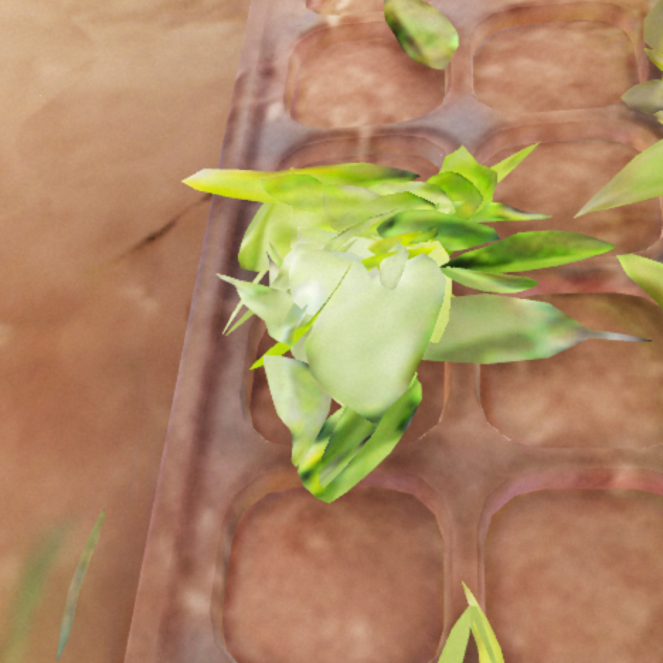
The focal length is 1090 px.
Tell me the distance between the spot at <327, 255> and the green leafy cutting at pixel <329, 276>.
0.004 m
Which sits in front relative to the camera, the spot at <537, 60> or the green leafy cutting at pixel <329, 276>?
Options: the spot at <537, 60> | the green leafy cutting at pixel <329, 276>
the green leafy cutting at pixel <329, 276>
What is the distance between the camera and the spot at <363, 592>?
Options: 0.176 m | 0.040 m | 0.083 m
0.176 m
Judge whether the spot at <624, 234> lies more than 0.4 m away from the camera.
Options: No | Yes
No
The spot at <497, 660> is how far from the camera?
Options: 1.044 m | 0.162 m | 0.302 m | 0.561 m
0.162 m
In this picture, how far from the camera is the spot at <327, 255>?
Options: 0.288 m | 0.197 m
0.197 m
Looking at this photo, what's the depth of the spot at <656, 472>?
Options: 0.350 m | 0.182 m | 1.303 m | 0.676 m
0.182 m
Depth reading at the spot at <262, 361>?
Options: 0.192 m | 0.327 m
0.192 m
